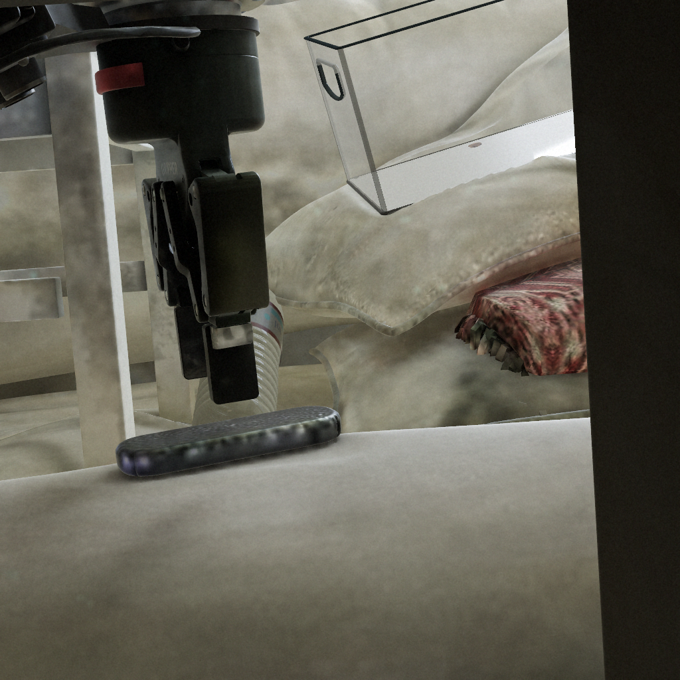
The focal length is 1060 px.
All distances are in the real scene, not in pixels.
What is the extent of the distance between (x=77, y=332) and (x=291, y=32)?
19.71 inches

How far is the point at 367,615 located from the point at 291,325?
77.9 cm

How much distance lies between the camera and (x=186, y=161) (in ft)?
1.517

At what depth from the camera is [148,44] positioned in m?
0.456

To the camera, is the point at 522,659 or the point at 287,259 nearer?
the point at 522,659

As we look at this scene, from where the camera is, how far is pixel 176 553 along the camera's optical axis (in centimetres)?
43.3

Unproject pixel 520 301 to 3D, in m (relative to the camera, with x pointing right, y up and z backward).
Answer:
(0.112, 0.024, -0.657)

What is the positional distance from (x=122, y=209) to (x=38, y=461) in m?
0.360

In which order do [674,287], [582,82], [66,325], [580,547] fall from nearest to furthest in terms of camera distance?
[674,287] → [582,82] → [580,547] → [66,325]

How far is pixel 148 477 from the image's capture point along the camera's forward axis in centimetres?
50.1

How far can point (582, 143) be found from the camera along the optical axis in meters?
0.231

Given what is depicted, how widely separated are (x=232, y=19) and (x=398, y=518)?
0.227 metres

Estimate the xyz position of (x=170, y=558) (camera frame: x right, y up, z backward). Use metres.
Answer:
(-0.069, -0.089, -0.431)

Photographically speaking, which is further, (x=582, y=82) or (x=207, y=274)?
(x=207, y=274)

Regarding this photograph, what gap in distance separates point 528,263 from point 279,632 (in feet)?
1.262

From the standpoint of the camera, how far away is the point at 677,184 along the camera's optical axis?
0.198m

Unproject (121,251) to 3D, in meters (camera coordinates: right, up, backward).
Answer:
(-0.214, 0.087, -1.036)

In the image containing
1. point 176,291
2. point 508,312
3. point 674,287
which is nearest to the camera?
point 674,287

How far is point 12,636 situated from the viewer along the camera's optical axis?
404 millimetres

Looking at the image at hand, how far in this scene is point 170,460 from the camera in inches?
19.70

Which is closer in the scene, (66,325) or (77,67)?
(77,67)

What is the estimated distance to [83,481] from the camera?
0.504 meters

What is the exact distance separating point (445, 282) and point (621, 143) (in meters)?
0.465
